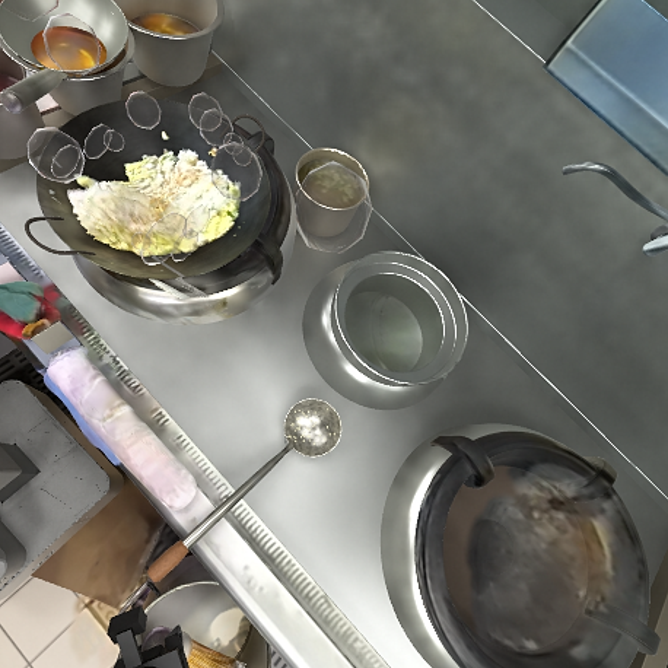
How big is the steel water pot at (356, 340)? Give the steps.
True size ≈ 38.7 cm
Opposite edges: (328, 384), (440, 271)
Size in the image = √((440 - 328)² + (384 - 271)²) = 159 px
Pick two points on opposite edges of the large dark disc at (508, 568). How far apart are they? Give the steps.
True size ≈ 53.9 cm
Opposite edges: (392, 607), (635, 526)
Size in the image = √((635 - 392)² + (607 - 526)²) = 256 px
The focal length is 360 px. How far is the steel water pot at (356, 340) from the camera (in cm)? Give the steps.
Depth = focal length · true size / size in the image = 360 · 38.7 / 159 = 87.6 cm
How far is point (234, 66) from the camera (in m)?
1.058
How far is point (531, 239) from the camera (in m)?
0.761
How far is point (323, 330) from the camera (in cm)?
82.5
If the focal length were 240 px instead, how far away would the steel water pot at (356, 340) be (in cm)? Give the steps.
Depth = focal length · true size / size in the image = 240 · 38.7 / 159 = 58.4 cm
